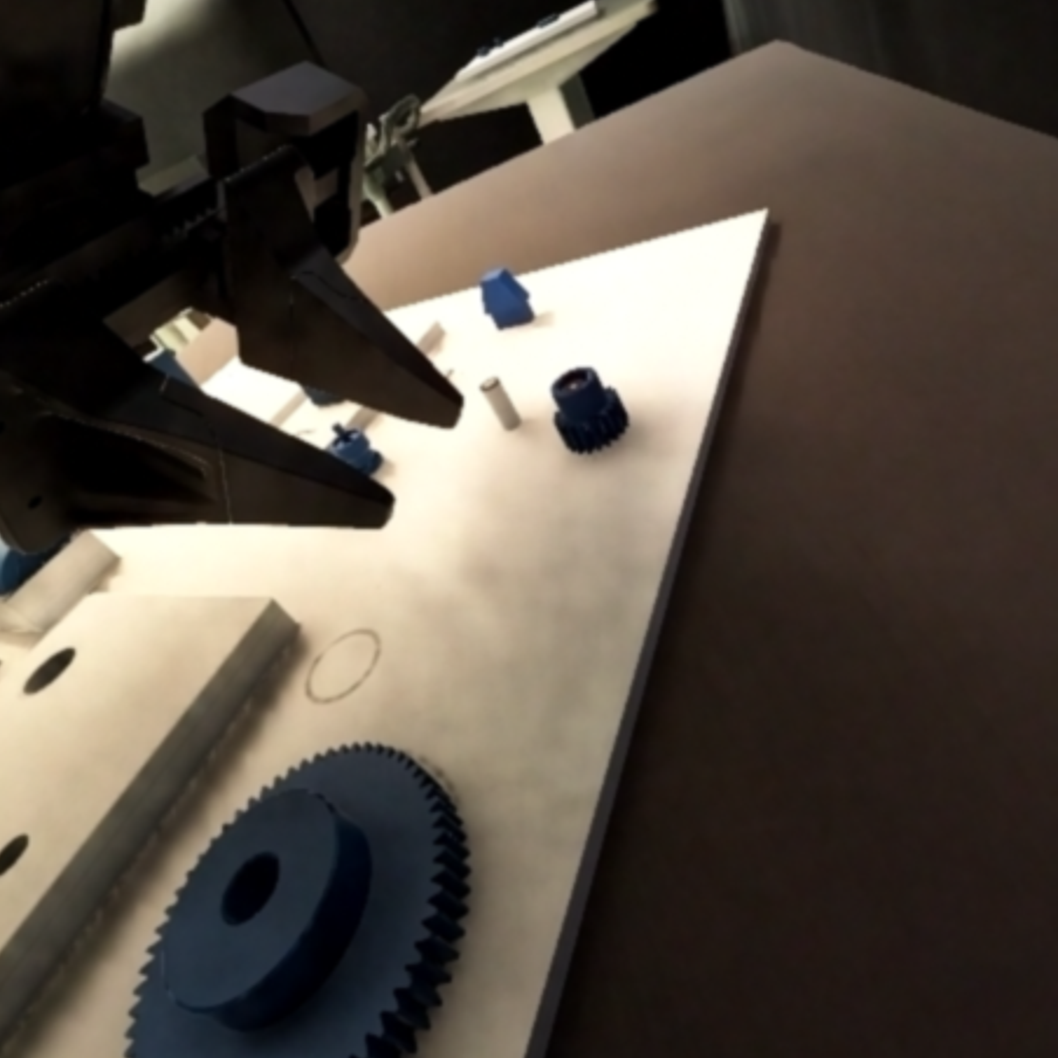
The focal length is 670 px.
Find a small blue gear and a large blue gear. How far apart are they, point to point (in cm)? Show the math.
Small blue gear: pixel (595, 415), depth ≈ 20.6 cm
Large blue gear: pixel (279, 897), depth ≈ 11.0 cm
Difference in the image plane ≈ 10.1 cm
Depth difference = 20.6 - 11.0 = 9.6 cm
Total distance = sqrt(difference in the image plane^2 + depth difference^2) = sqrt(10.1^2 + 9.6^2) = 13.9 cm
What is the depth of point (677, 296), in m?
0.272
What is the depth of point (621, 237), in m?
0.373
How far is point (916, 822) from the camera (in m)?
0.106
